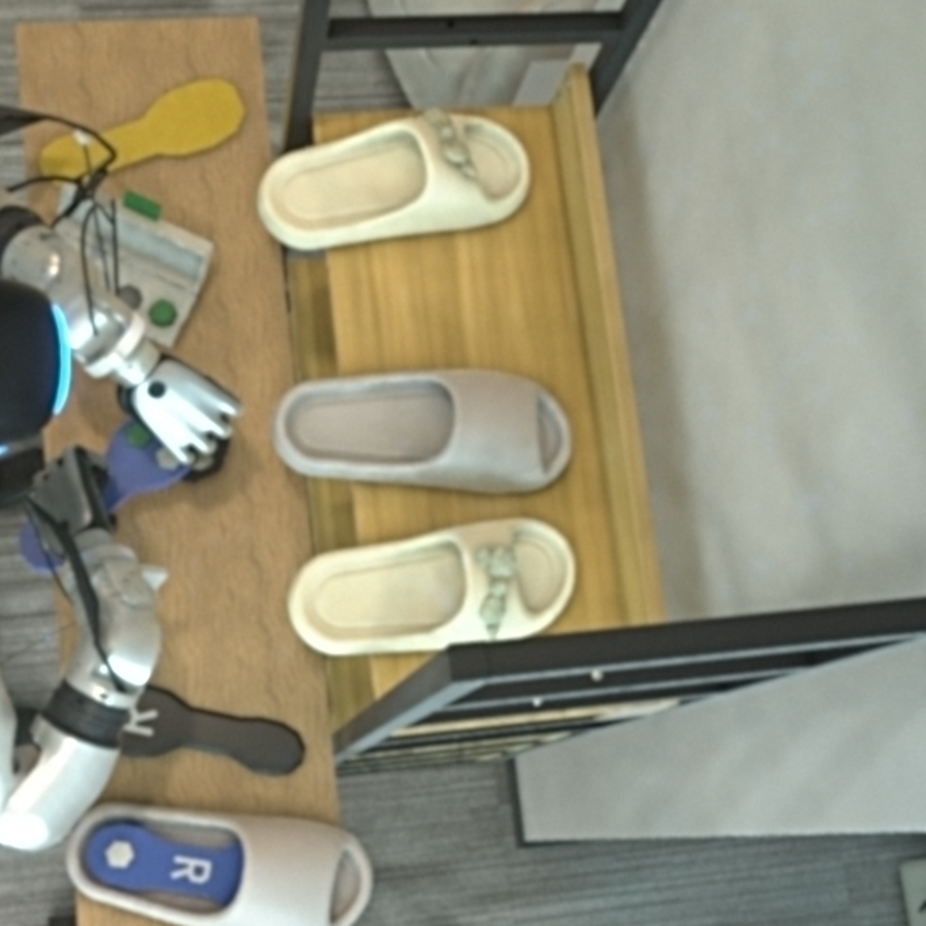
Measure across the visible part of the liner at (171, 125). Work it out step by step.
True size: about 6.4 cm
Opposite edges: (162, 97), (181, 155)
Size in the image = sqrt((181 - 162)^2 + (155 - 97)^2) = 61 px
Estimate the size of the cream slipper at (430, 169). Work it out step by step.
True size: about 25.4 cm
Opposite edges: (258, 193), (526, 157)
Size in the image = sqrt((526 - 258)^2 + (193 - 157)^2) = 270 px
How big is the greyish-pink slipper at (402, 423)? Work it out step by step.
True size: about 26.9 cm
Opposite edges: (273, 411), (571, 439)
Size in the image = sqrt((571 - 273)^2 + (439 - 411)^2) = 299 px
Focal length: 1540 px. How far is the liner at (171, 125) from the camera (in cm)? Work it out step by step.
Distance from the camera = focal length * true size / size in the image = 1540 * 6.4 / 61 = 161.6 cm
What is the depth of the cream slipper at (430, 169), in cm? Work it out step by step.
Distance from the camera = focal length * true size / size in the image = 1540 * 25.4 / 270 = 144.9 cm
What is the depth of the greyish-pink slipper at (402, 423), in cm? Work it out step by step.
Distance from the camera = focal length * true size / size in the image = 1540 * 26.9 / 299 = 138.5 cm
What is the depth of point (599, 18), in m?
1.335
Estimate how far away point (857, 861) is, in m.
2.264
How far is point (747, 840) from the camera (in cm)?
224.8
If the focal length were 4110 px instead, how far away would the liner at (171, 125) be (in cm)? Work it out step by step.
Distance from the camera = focal length * true size / size in the image = 4110 * 6.4 / 61 = 431.2 cm
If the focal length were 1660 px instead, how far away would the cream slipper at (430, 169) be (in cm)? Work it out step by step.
Distance from the camera = focal length * true size / size in the image = 1660 * 25.4 / 270 = 156.2 cm
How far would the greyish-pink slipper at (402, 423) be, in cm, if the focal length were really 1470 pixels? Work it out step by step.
Distance from the camera = focal length * true size / size in the image = 1470 * 26.9 / 299 = 132.3 cm
